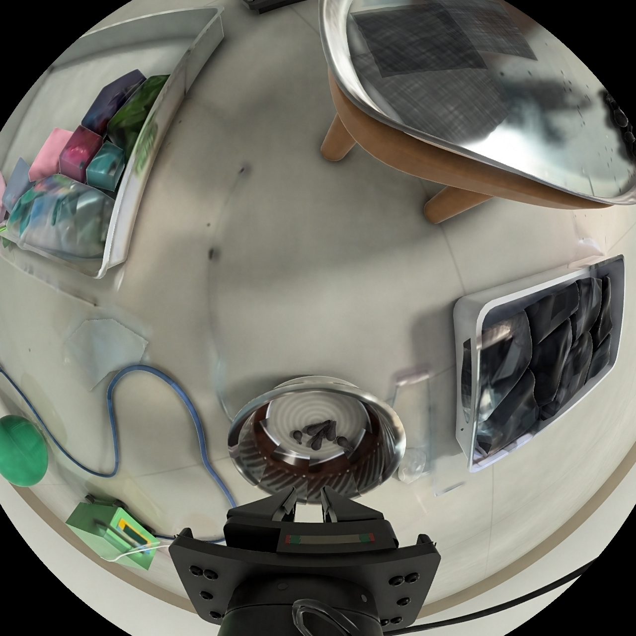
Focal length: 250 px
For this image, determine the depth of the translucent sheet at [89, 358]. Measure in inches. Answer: It's roughly 10.1 in from the lens.
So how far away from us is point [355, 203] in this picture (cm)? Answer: I'd say 21.7 cm.
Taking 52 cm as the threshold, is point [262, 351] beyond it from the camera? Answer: no
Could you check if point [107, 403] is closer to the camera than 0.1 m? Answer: no
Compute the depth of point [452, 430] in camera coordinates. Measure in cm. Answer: It's about 28.7 cm away.
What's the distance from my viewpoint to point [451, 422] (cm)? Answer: 28.3 cm.
